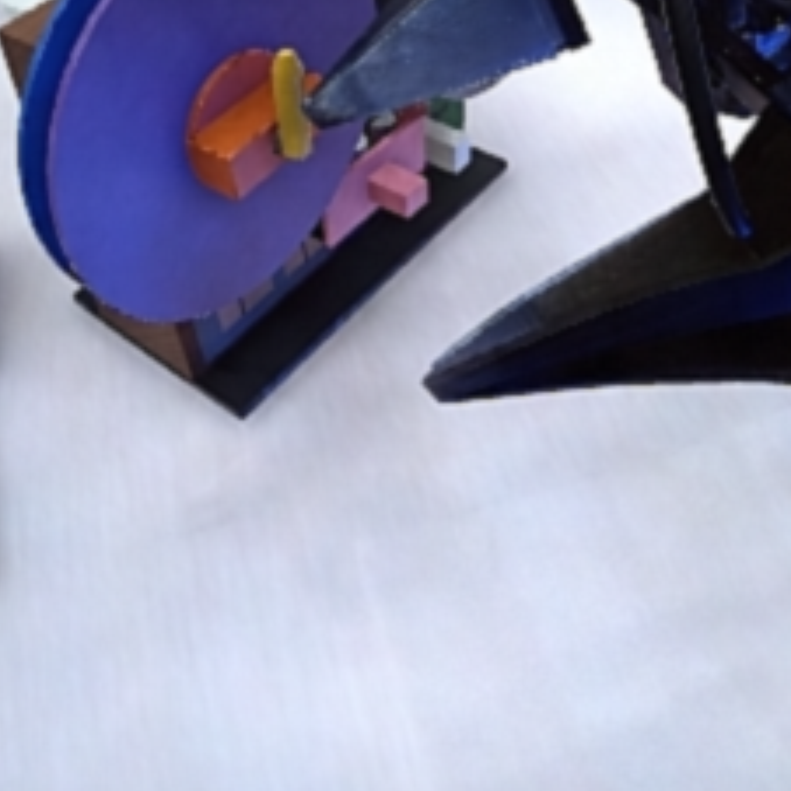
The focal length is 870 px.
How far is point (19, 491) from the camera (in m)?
0.312
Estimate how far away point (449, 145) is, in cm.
37.1
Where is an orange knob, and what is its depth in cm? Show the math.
Location: (243, 127)
Endpoints: (226, 60), (240, 199)
Size in pixels = sqrt((240 - 226)^2 + (199 - 60)^2) = 140 px
Real size ≈ 3.8 cm
Depth = focal length * real size / size in pixels = 870 * 3.8 / 140 = 23.6 cm
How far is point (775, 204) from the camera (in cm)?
11.7
